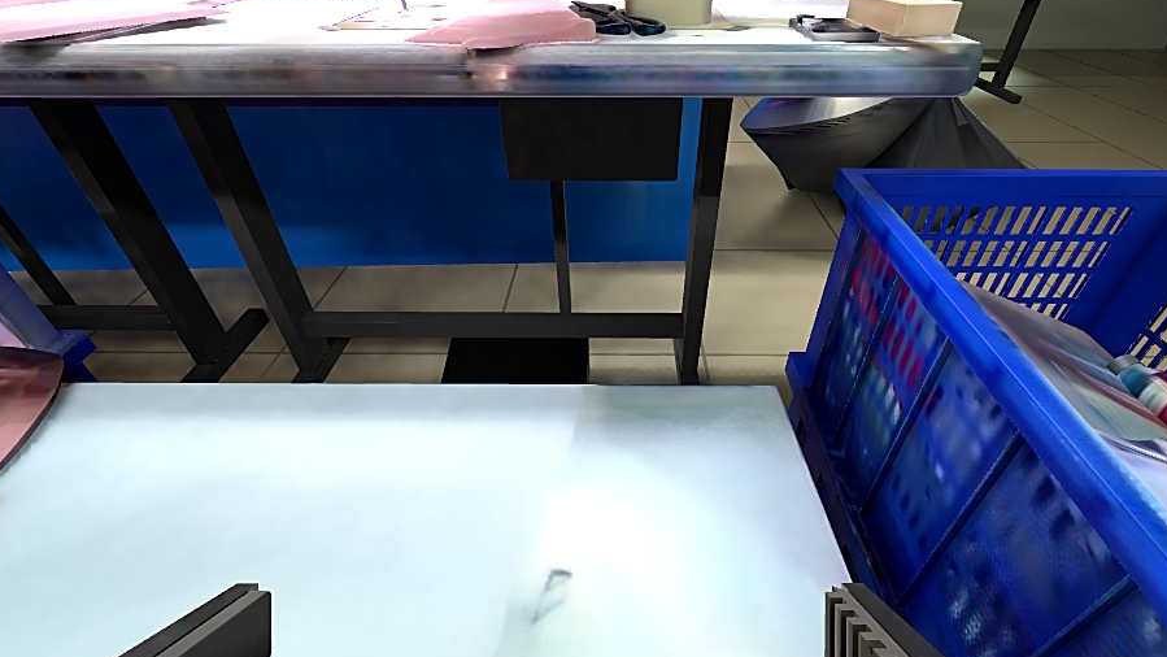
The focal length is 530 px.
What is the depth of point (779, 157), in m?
1.666
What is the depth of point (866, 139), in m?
1.509
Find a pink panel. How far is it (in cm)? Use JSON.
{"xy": [558, 21], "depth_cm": 60.4}
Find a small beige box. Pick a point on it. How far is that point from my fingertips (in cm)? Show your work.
Where the fingertips would meet: at (549, 622), depth ≈ 8.9 cm
Small beige box: at (908, 20), depth ≈ 55.9 cm
Ahead = object depth - fingertip depth = 55.9 - 8.9 = 47.0 cm
Right of the fingertips ≈ 32.0 cm
Down from the fingertips ≈ -38.6 cm
Total distance = √(ahead² + right² + down²) = √(47.0² + 32.0² + (-38.6)²) = 68.7 cm
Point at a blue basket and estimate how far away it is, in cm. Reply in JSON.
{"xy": [1045, 512], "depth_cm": 34.6}
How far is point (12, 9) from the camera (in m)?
0.682
